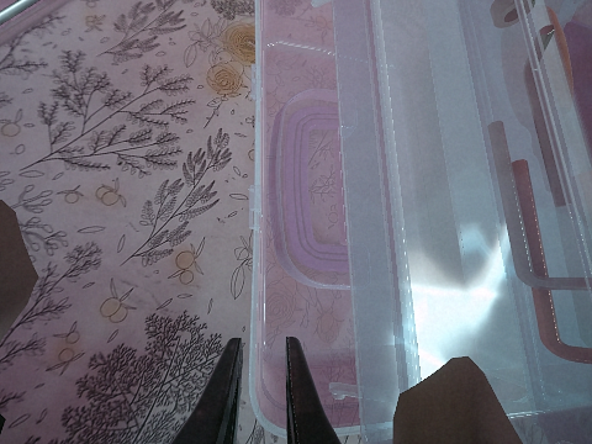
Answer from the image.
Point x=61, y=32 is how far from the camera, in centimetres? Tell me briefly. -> Roughly 16.0 centimeters from the viewpoint.
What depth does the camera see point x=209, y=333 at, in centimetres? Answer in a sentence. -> The camera is 15.3 centimeters from point x=209, y=333.
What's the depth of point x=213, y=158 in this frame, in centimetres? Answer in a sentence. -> Point x=213, y=158 sits about 17.7 centimeters away.
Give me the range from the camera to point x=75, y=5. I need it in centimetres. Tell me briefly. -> Around 16.7 centimeters.
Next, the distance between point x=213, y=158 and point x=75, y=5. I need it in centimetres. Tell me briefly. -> Around 14.5 centimeters, point to point.
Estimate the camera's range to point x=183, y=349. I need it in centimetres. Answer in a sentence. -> The depth is 14.6 centimeters.
